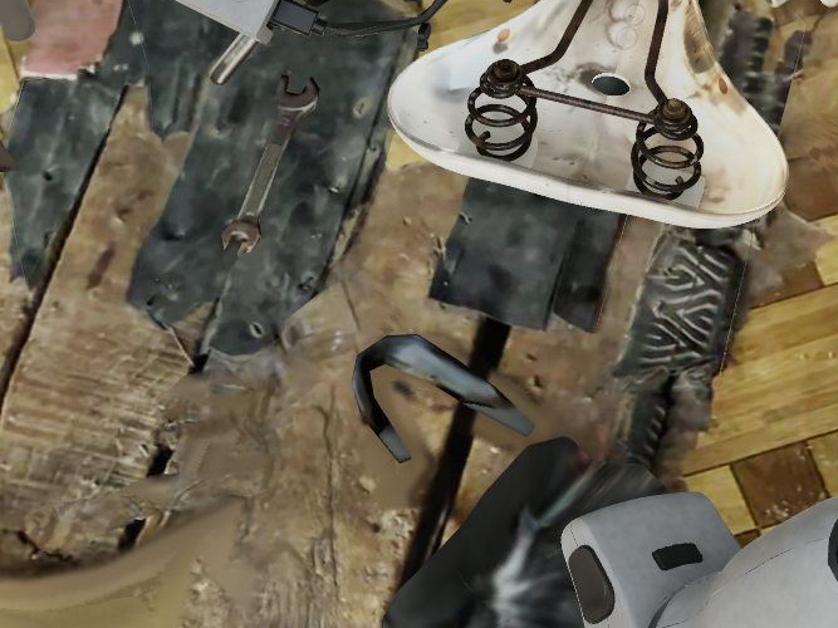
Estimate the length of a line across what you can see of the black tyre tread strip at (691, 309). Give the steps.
Real size ≈ 5.3 cm
Edges: (640, 297), (732, 319)
Apparent size = √((732 − 640)² + (319 − 297)²) = 95 px
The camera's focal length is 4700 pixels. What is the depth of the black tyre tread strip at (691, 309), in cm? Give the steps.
Distance from the camera = focal length × real size ÷ apparent size = 4700 × 5.3 ÷ 95 = 262.2 cm
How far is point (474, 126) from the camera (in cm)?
269.6
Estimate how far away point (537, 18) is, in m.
2.74
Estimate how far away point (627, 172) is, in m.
2.70
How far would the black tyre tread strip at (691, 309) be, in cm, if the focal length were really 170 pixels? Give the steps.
Distance from the camera = focal length × real size ÷ apparent size = 170 × 5.3 ÷ 95 = 9.5 cm
